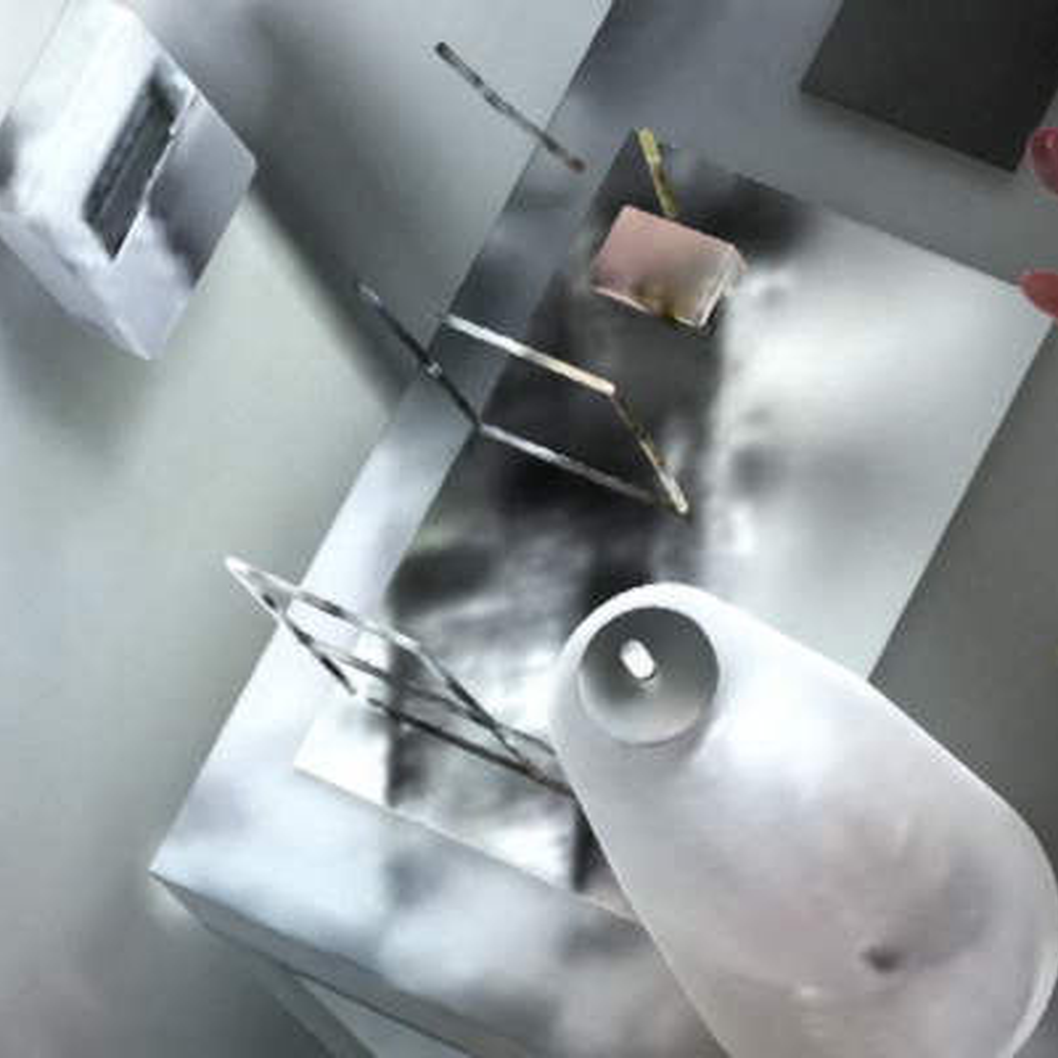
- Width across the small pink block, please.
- 3 centimeters
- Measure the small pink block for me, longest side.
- 4 centimeters
